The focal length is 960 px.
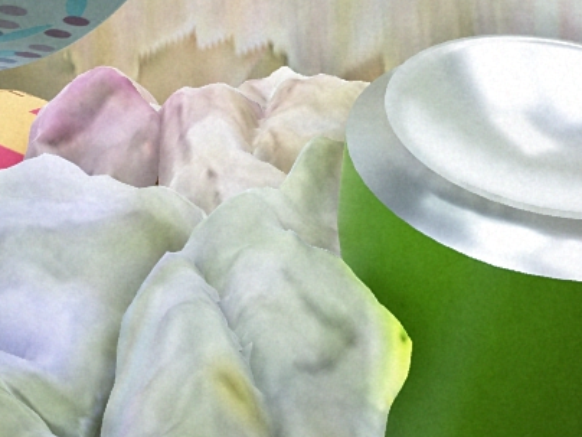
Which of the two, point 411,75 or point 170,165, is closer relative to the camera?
point 411,75

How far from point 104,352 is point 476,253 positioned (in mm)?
55

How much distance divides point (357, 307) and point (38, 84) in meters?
0.151

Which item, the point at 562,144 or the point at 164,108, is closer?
the point at 562,144

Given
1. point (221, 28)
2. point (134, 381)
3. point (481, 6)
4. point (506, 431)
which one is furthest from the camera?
point (221, 28)

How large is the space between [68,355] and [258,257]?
33mm

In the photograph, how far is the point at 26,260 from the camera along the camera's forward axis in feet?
0.480

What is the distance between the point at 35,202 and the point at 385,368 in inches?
2.52

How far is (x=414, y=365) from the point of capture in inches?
5.72

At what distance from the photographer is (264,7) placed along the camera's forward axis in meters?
0.212

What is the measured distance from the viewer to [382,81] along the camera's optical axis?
6.18 inches

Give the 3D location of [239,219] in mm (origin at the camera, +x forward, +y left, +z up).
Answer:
(142, 8, 0)

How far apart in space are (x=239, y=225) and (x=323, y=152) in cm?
2.6

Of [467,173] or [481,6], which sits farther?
[481,6]

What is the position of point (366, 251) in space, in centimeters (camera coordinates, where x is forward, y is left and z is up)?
(14.4, -1.1, -0.5)

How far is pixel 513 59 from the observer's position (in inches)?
6.32

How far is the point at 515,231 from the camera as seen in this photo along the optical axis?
0.128 metres

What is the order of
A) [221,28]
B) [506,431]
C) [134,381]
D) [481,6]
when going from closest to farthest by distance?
[134,381] < [506,431] < [481,6] < [221,28]

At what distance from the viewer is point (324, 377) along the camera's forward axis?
127mm

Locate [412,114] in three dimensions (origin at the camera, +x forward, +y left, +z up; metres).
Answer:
(0.146, -0.018, 0.016)

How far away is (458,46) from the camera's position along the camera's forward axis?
15.9 centimetres

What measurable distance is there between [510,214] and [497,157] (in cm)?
2.4

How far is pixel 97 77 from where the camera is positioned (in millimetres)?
190
